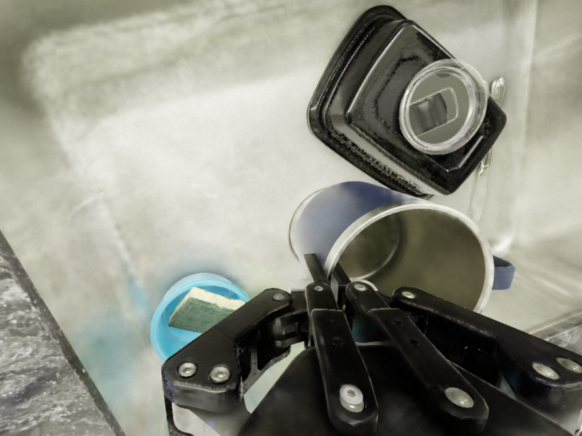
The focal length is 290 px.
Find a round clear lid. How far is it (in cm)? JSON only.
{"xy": [459, 106], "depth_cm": 29.9}
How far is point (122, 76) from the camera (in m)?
0.278
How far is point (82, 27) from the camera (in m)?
0.247
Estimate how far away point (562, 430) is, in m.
0.069
